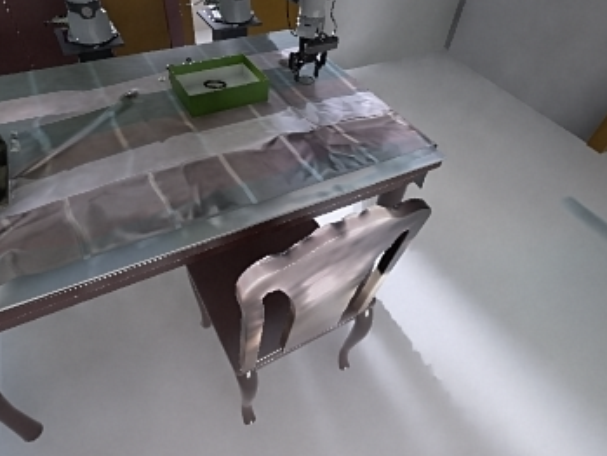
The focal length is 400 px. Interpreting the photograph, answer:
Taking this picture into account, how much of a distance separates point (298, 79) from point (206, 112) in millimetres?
378

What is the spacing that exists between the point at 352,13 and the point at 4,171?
8.542ft

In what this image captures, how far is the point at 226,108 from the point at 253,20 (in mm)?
763

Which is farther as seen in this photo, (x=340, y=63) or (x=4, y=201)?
(x=340, y=63)

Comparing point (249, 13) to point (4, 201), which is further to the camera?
point (249, 13)

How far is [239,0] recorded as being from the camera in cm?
171.4

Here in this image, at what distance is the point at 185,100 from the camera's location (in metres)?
1.264

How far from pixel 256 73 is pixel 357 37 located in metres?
1.984

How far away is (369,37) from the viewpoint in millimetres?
3108

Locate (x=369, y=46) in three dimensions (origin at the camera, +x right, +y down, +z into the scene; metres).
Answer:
(0.510, -1.437, 3.165)

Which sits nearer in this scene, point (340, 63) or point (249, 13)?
point (249, 13)

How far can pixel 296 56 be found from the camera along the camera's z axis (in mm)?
1372

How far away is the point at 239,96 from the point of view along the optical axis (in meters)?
1.299

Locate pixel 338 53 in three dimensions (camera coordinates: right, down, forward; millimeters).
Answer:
(255, -1339, 3055)

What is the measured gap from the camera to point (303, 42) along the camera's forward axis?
1.347m

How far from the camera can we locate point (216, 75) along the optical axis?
1.426 m

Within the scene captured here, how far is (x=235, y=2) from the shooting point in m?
1.713
